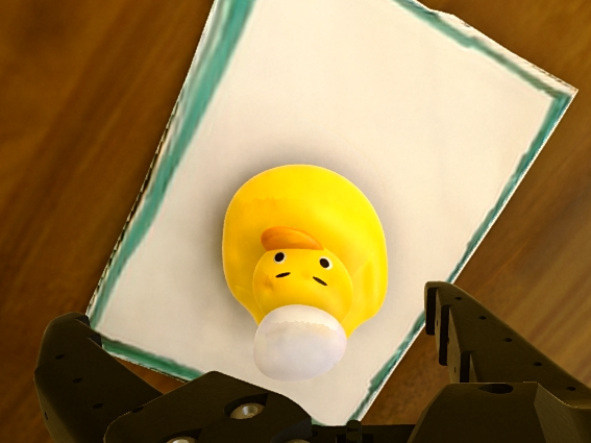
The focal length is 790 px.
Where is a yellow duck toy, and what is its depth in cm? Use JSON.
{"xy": [306, 280], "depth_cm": 20.2}
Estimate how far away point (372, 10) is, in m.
0.223
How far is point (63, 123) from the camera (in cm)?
23.6
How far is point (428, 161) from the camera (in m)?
0.244
